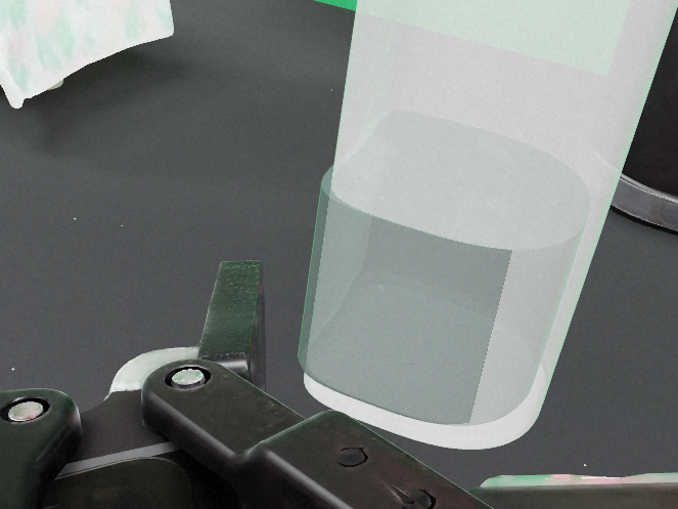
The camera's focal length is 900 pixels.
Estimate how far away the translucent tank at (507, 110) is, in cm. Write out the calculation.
True size ~ 7.5 cm
Edge pixels: (348, 58), (628, 151)
Size in pixels = sqrt((628 - 348)**2 + (151 - 58)**2) = 295 px
Distance = focal length * true size / size in pixels = 900 * 7.5 / 295 = 22.9 cm
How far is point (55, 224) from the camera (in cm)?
35.3
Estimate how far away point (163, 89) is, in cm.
46.6
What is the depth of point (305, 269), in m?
0.349
